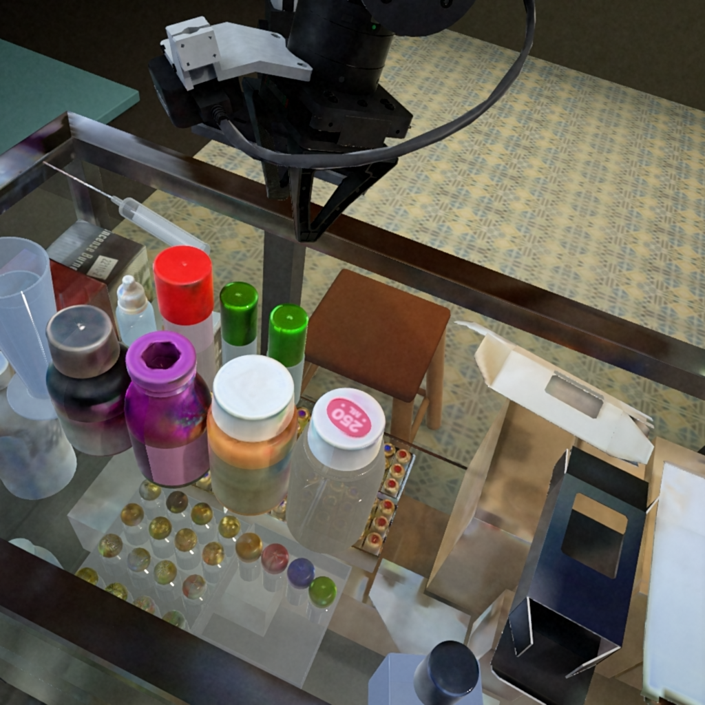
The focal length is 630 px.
Out of the black cardboard box @ 602,508 and the clear syringe @ 131,211, which is closer in? Answer: The black cardboard box
Can you estimate how far the white carton @ 510,370 is from the black cardboard box @ 602,508? Answer: 12.5 centimeters
What's the camera depth reading for the white carton @ 510,370? Answer: 49.7 centimeters
I'd like the distance from the camera to pixel 645,324. Answer: 199.8 centimeters
